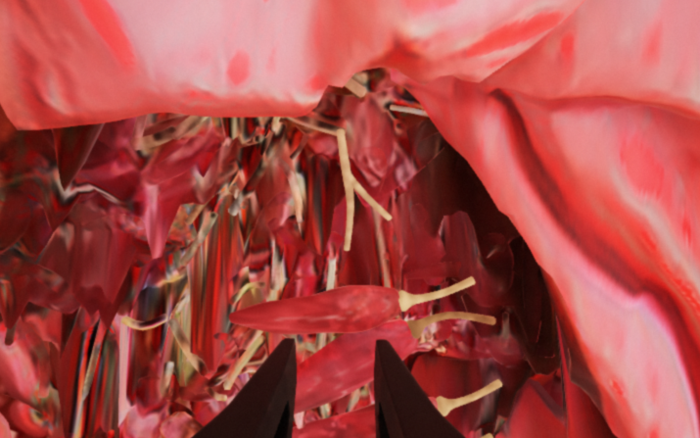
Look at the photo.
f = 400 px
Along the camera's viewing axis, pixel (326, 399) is 21 cm out.
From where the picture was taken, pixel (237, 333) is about 20 cm away.
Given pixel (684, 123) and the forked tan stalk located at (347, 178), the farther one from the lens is the forked tan stalk located at (347, 178).
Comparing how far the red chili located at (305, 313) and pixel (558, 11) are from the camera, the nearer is pixel (558, 11).
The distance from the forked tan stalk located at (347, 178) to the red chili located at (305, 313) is 7 cm.
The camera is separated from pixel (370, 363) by 20 cm.
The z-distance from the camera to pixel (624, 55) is 13 cm.
